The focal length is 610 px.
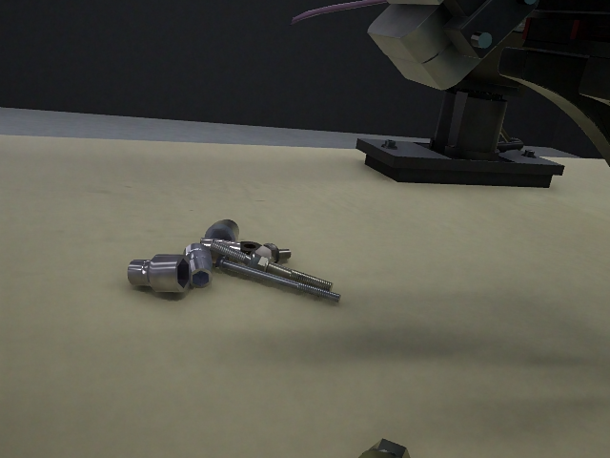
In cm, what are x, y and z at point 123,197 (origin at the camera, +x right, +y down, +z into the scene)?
(-12.0, -2.1, 40.2)

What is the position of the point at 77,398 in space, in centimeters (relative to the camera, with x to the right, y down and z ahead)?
(-7.4, 5.5, 19.8)

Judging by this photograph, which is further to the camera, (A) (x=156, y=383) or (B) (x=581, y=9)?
(A) (x=156, y=383)

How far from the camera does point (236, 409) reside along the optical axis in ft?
0.671

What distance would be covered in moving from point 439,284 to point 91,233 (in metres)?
0.195

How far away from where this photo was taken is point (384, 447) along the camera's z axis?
17.3 centimetres

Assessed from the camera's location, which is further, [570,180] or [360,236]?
[570,180]

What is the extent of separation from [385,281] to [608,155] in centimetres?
13.0

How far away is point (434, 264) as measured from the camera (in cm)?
36.6

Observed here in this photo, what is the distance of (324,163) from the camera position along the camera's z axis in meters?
0.594

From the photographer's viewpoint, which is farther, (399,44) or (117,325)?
(117,325)

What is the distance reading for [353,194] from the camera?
0.498 metres

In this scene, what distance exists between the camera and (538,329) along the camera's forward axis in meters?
0.300

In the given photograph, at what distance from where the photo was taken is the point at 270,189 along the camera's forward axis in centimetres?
47.5

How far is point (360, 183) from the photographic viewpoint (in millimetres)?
537

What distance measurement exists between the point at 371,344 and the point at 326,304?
3.9cm

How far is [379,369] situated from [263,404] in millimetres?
55

